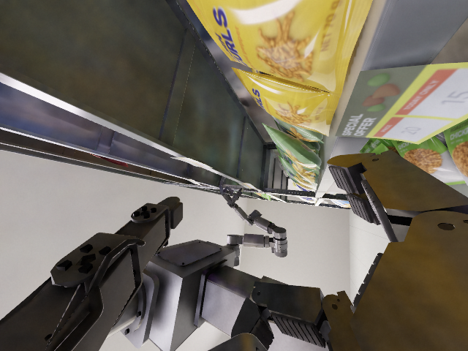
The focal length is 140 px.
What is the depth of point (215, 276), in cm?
45.8
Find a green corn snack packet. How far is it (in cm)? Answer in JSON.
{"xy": [304, 160], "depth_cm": 39.2}
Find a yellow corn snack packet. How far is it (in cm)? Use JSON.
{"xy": [301, 99], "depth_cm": 21.9}
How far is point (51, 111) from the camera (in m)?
0.45
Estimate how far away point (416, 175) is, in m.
0.06
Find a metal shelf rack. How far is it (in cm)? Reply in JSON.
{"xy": [394, 111], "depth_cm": 12.2}
